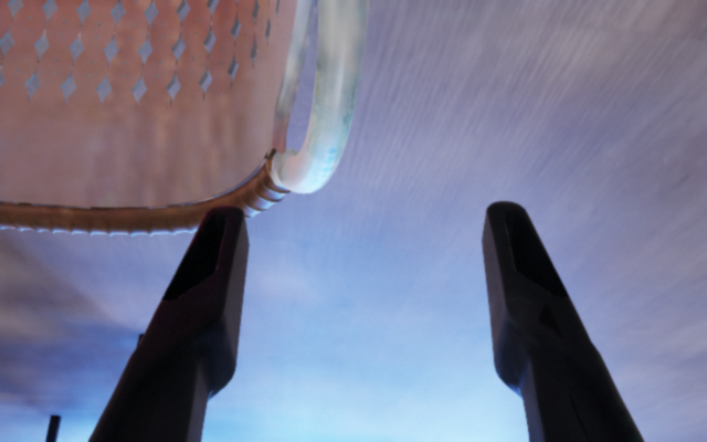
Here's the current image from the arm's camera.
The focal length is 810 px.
<question>Along the tool's pointing axis, how far past the tip is the spot at [85, 21], in mm?</question>
<answer>The forward offset of the spot at [85, 21] from the gripper's fingertips along the tool axis is 170 millimetres.</answer>
<question>Which is closer to your fingertips, the spot at [90, 24] or the laundry basket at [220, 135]?</question>
<answer>Of the spot at [90, 24] and the laundry basket, the one with less distance to the fingertips is the laundry basket.</answer>
<question>Where does the spot at [474, 176] sit laterally compared with the fingertips, in mm?</question>
<answer>The lateral shift required before the jaws line up with the spot at [474, 176] is 82 millimetres right.</answer>
<question>Which direction and how far sideways to align the fingertips with the spot at [85, 21], in mm?</question>
<answer>The lateral shift required before the jaws line up with the spot at [85, 21] is 99 millimetres left.</answer>
